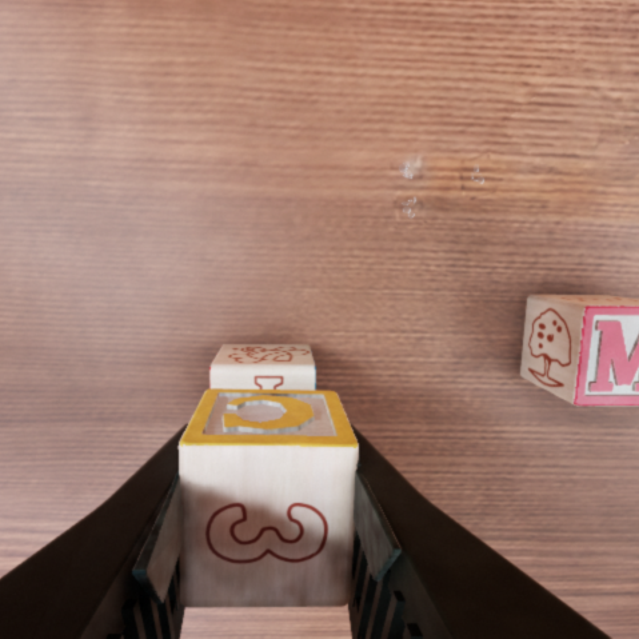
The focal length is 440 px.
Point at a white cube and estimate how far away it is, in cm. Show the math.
Position in the image: (292, 548)
Edge pixels: (181, 497), (353, 497)
Size in the image = 353 − 181 = 172 px
True size ≈ 2.8 cm
Depth = focal length × true size ÷ size in the image = 440 × 2.8 ÷ 172 = 7.2 cm
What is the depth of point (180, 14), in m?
0.136
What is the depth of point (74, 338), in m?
0.151
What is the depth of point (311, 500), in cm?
7.3
